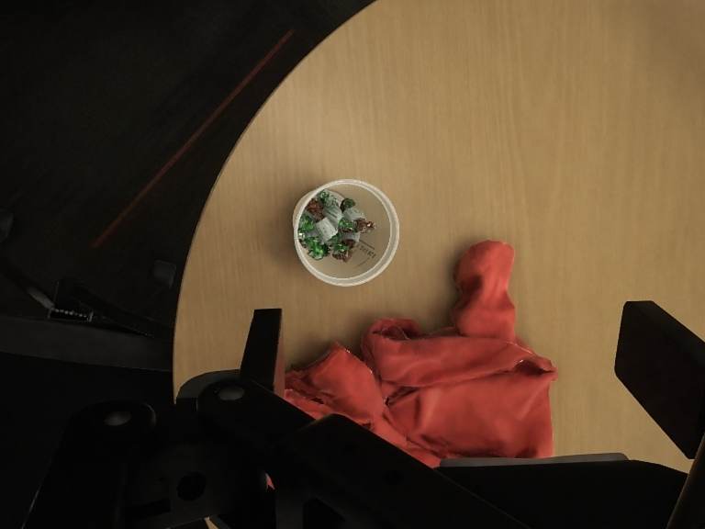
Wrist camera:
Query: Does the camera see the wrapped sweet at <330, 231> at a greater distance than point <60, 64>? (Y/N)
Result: N.
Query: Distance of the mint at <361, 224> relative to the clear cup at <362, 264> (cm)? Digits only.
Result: 4.0
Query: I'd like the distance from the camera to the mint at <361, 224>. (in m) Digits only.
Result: 0.600
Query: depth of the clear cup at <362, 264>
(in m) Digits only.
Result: 0.588
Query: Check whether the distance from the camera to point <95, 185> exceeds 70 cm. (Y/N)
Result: Y.
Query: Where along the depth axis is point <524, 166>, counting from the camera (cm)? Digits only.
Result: 69.7
